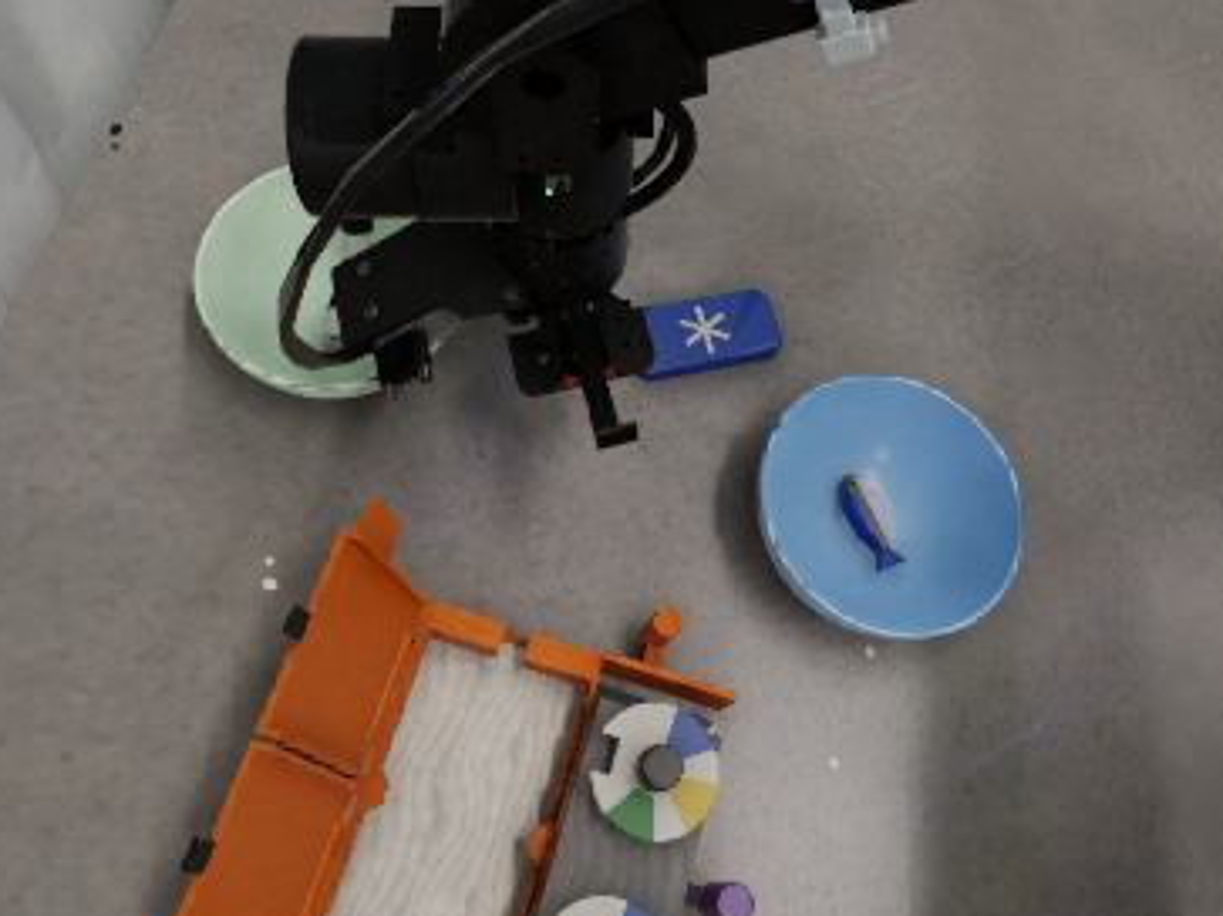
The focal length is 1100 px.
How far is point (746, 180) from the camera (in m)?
0.652
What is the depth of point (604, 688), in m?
0.494
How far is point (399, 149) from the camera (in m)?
0.259
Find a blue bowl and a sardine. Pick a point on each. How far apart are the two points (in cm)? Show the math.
Blue bowl: pixel (928, 476), depth ≈ 56.7 cm
Sardine: pixel (874, 530), depth ≈ 54.5 cm
Offset across the image ≈ 4.1 cm
Depth offset = 56.7 − 54.5 = 2.2 cm
Total distance = √(offset across the image² + depth offset²) = √(4.1² + 2.2²) = 4.7 cm
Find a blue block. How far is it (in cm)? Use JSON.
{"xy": [709, 348], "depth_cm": 58.3}
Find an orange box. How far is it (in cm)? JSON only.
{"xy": [372, 658], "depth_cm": 42.6}
